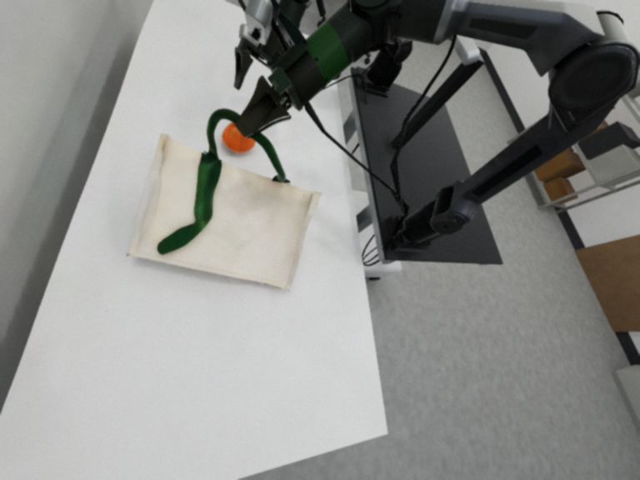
Query: is point column 236, row 450 behind point column 628, row 63 depth-wise
True or false?
Result: True.
Query: how far away is point column 628, row 63 from the cream bag located at column 191, row 187
Give it in millimetres.
Result: 599 mm.
Query: Ranking the cream bag located at column 191, row 187 and point column 398, row 324 by distance from the camera, which comes out farther?
Result: Point column 398, row 324.
Query: Does point column 307, row 477 appear deeper in the image than point column 139, row 151? True or false?
Result: True.
